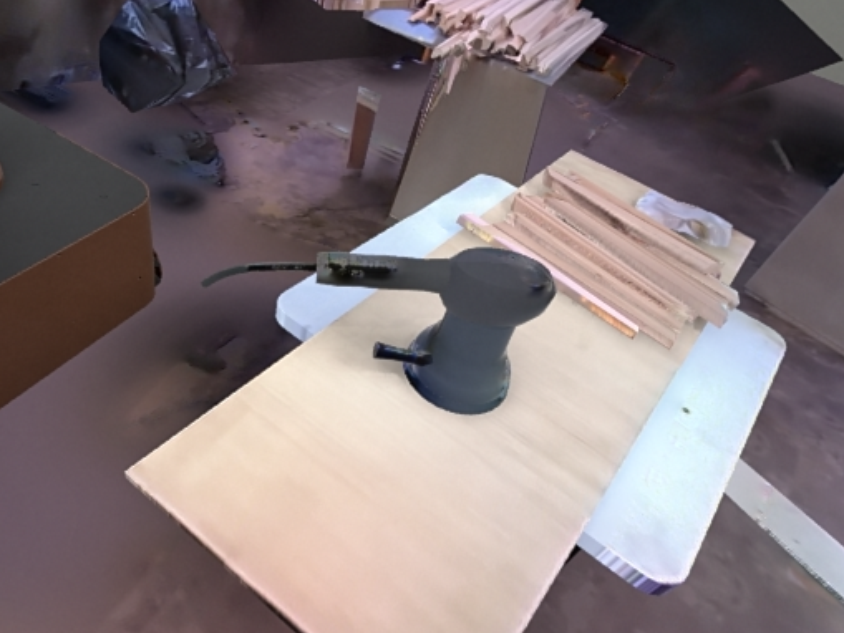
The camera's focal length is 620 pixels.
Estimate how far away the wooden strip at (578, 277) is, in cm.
80.7
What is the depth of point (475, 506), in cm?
56.3
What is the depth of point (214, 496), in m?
0.524
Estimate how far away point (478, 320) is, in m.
0.575
